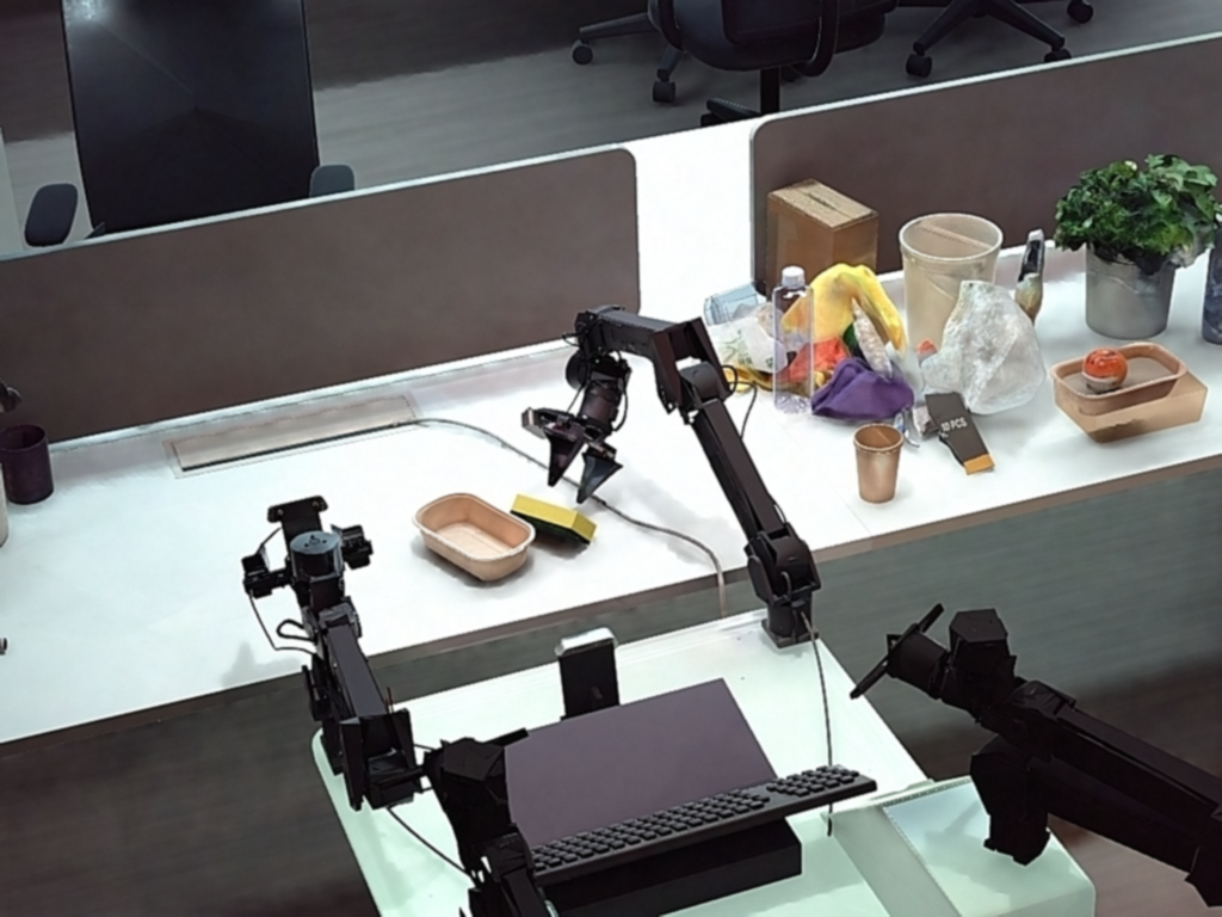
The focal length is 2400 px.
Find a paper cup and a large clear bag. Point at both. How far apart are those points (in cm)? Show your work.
Paper cup: at (878, 451), depth ≈ 343.4 cm
Large clear bag: at (1012, 357), depth ≈ 353.3 cm
Offset in the image plane ≈ 25.0 cm
Depth offset = 353.3 - 343.4 = 9.9 cm
Straight-line distance = √(offset in the image plane² + depth offset²) = √(25.0² + 9.9²) = 26.9 cm
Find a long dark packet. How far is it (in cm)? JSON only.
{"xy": [962, 443], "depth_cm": 357.8}
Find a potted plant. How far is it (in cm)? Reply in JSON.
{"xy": [1136, 288], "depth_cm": 381.5}
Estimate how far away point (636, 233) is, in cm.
385.2
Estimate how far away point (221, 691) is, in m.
3.169
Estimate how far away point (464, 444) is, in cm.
367.7
